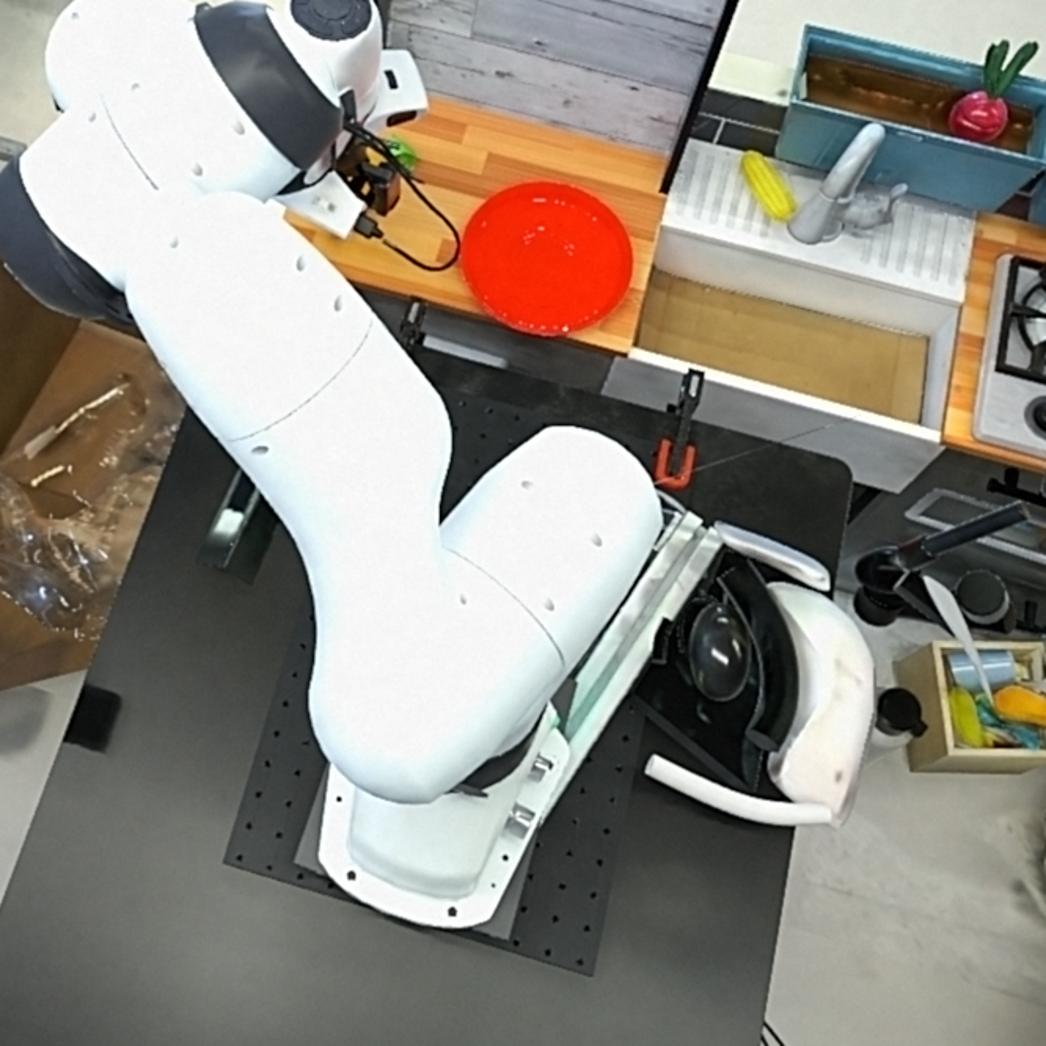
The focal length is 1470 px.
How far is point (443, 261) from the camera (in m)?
1.58
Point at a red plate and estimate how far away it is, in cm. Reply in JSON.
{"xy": [575, 253], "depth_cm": 157.6}
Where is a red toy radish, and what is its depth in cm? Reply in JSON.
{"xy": [965, 123], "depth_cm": 146.9}
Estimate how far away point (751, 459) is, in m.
1.33
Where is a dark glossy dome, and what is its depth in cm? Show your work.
Location: (715, 671)
Endpoints: (720, 603), (720, 700)
Size in pixels = 700 - 603 = 97 px
True size ~ 7.7 cm
Depth = focal length * true size / size in pixels = 1470 * 7.7 / 97 = 116.7 cm
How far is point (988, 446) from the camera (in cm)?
148.3
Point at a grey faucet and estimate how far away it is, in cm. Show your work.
Location: (826, 198)
Endpoints: (796, 240), (884, 134)
Size in pixels = sqrt((884 - 796)**2 + (240 - 134)**2) = 138 px
True size ~ 12.7 cm
Depth = focal length * true size / size in pixels = 1470 * 12.7 / 138 = 135.3 cm
